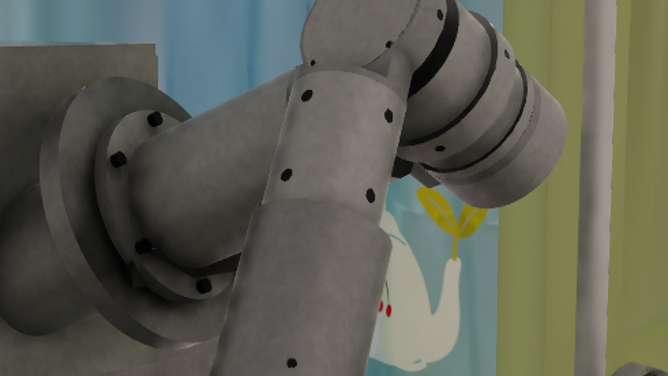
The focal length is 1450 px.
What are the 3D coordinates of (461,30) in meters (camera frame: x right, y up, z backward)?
(0.061, 0.076, -0.712)

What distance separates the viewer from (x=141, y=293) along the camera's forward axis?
2.651 feet

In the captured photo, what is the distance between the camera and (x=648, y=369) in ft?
2.70

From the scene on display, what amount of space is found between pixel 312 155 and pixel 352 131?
0.071 ft

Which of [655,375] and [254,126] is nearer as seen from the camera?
[254,126]

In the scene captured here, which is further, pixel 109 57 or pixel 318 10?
pixel 109 57

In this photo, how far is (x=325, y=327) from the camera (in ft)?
2.02

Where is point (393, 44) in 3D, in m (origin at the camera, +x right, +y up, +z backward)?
(0.028, 0.067, -0.686)

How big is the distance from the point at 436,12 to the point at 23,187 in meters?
0.31

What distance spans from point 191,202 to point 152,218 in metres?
0.03

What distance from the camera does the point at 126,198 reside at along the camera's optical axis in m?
0.81

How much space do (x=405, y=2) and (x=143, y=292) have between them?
0.23 metres

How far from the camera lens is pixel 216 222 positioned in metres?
0.79

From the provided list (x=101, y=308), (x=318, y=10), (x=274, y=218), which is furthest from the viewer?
(x=101, y=308)

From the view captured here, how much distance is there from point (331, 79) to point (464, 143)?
0.09 metres

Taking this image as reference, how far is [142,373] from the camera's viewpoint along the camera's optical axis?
1568 millimetres

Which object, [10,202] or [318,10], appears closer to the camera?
[318,10]

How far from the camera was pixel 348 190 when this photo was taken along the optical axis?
2.124 feet

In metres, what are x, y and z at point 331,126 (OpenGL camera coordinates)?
(-0.001, 0.028, -0.659)

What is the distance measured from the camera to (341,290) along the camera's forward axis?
2.049ft

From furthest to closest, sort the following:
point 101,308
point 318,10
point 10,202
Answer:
point 10,202 > point 101,308 > point 318,10

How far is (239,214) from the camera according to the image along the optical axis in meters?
0.79

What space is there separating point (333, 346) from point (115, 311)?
0.706ft
